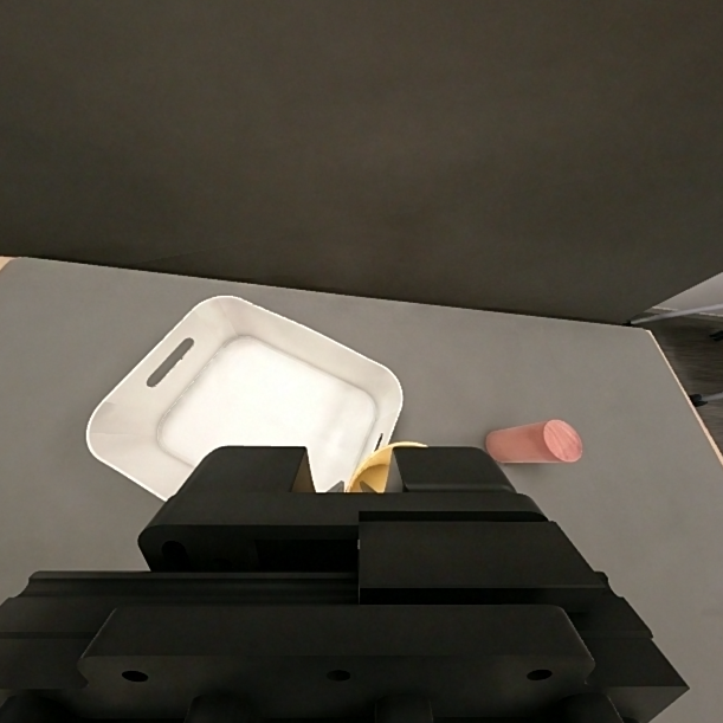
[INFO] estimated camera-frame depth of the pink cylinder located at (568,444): 0.27 m
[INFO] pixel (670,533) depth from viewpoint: 0.35 m
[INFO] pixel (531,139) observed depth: 0.25 m
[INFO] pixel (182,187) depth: 0.30 m
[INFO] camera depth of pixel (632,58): 0.20 m
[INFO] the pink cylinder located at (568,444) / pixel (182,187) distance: 0.56 m
